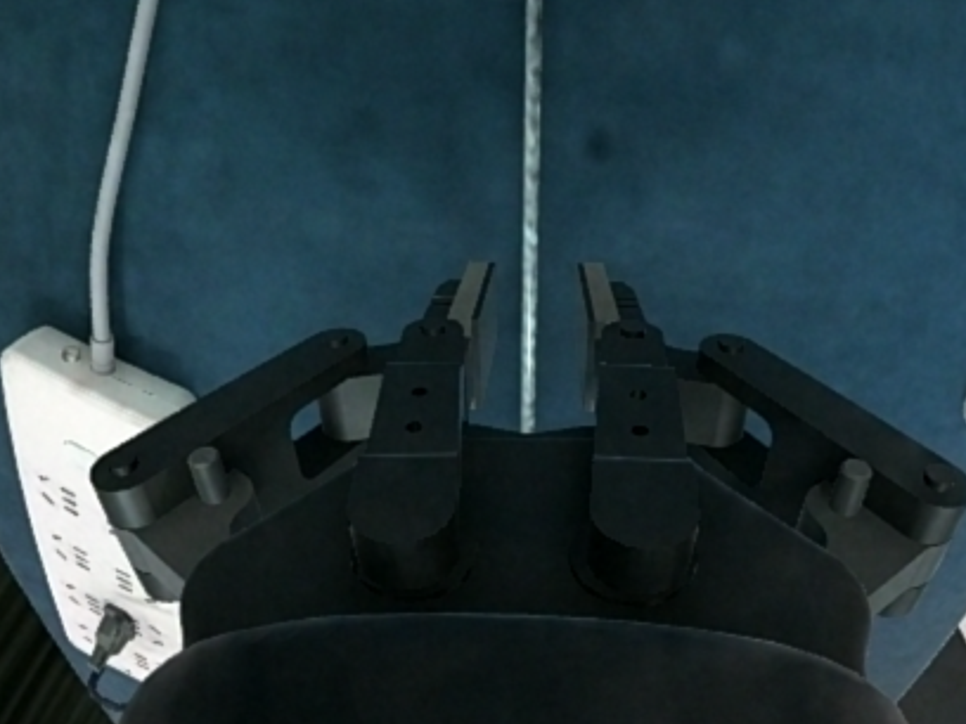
Looking through the wrist camera, do I go up or down to face the thin stick head-on? Return JSON. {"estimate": "up"}
In your own frame, how far and which ways do you need to move to touch the white power strip cable, in cm? Return JSON. Count right and down and forward as positive. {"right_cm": -14.4, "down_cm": -2.8, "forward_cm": 2.8}
Does the surface at x=957, y=67 lie left or right of the jaws? Return JSON. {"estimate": "right"}
If the jaws kept going straight ahead, would they pass within 2 centimeters of the surface at x=448, y=176? Return JSON. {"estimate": false}
How far to the left or right of where the gripper is pointing is the surface at x=375, y=88, in cm? Return JSON. Use signs: + is right. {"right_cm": -4.7}
How far forward until the jaws are level with the surface at x=375, y=88, in cm? Return JSON. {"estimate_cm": 3.6}
How far must the end effector move forward until its tips are level with the thin stick, in cm? Return JSON. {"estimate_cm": 3.1}
